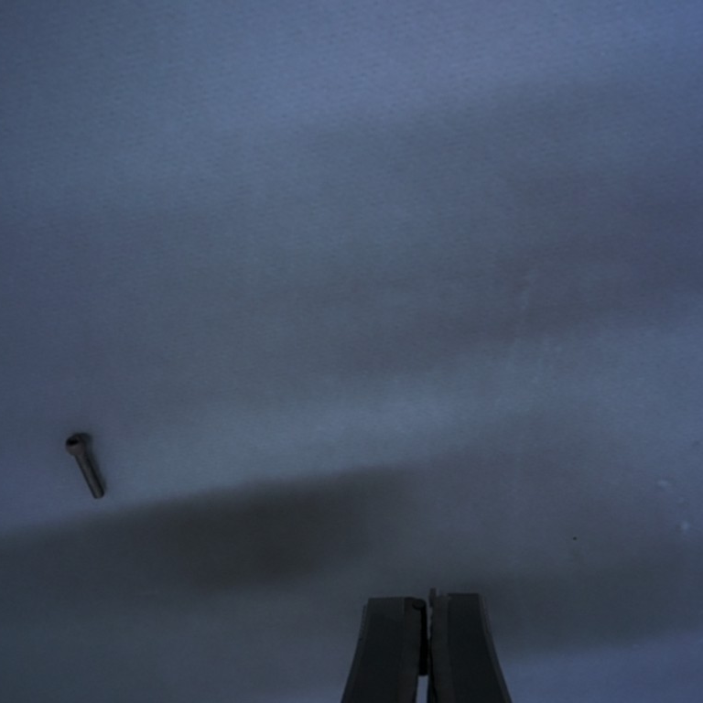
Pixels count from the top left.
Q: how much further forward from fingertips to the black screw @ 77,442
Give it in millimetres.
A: It's 33 mm.
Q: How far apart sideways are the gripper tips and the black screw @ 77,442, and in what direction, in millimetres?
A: Maybe 56 mm to the left.
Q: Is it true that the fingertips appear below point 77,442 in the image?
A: Yes.
